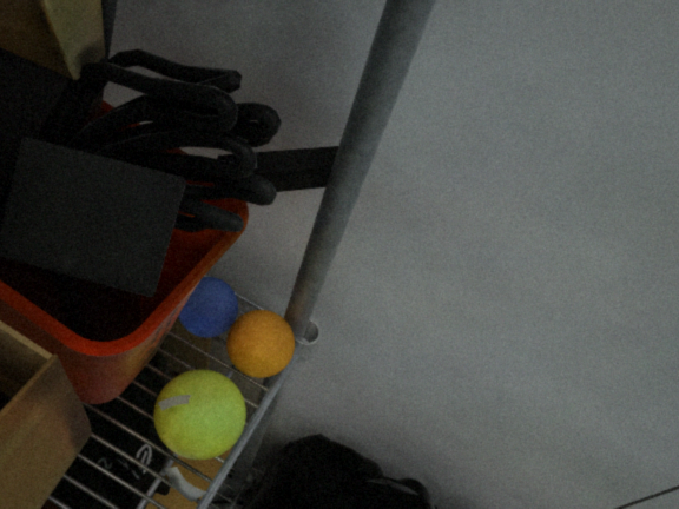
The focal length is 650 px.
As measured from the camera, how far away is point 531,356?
651 millimetres

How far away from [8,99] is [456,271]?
1.290 feet

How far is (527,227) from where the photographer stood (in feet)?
1.730

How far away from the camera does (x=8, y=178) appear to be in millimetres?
435

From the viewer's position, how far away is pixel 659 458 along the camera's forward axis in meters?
0.687

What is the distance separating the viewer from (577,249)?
522 millimetres

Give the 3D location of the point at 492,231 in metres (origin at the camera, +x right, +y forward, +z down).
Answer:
(0.127, 0.547, -0.019)

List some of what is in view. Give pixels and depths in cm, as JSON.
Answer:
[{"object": "yellow-green ball", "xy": [188, 416], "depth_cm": 54.1}, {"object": "orange ball", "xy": [258, 341], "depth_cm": 59.2}]

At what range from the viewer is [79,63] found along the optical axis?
41.4cm

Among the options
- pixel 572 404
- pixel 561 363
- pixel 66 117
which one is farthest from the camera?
pixel 572 404

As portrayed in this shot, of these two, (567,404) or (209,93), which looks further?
(567,404)

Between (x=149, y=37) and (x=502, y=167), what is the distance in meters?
0.314

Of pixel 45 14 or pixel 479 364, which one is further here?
pixel 479 364

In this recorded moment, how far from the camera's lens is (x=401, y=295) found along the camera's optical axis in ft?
2.191

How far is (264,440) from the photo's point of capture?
1.179m

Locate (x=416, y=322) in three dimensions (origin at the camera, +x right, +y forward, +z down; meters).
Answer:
(0.082, 0.692, 0.072)

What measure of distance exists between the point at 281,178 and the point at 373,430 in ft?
1.872

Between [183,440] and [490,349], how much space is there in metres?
0.320
